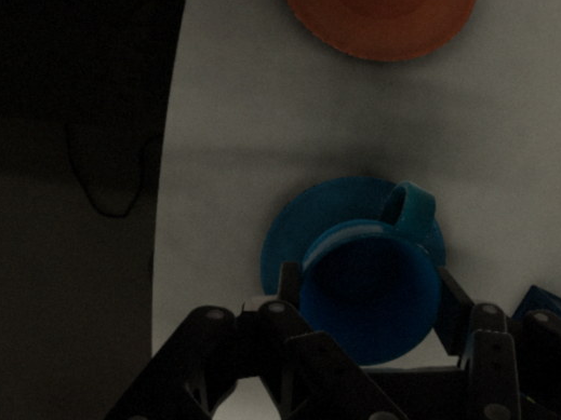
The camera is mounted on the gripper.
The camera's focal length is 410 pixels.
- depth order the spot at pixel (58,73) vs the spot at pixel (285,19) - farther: the spot at pixel (58,73)
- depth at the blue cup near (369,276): 7.3 in
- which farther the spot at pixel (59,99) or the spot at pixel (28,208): the spot at pixel (28,208)
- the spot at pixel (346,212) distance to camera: 8.1 in
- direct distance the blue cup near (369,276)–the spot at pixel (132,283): 34.9 in
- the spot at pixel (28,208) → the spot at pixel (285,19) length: 38.7 in
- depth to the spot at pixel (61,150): 34.5 in
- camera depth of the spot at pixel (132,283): 37.8 in
